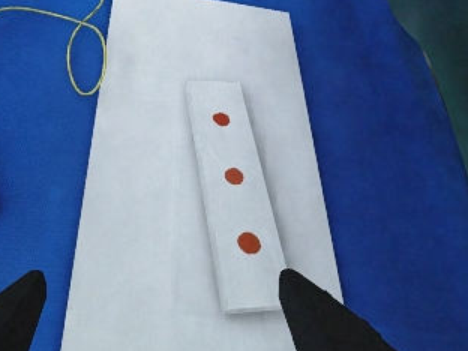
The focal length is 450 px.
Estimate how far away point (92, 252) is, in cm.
34.8
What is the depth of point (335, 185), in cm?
45.0
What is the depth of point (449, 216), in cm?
45.6
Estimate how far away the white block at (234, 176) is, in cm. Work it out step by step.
Physical span ≈ 21.7 cm
Edge pixels: (219, 81), (257, 311)
Span in the image = √((257 - 219)² + (311 - 81)²) = 233 px
Depth = focal length × physical span / span in the image = 450 × 21.7 / 233 = 41.9 cm
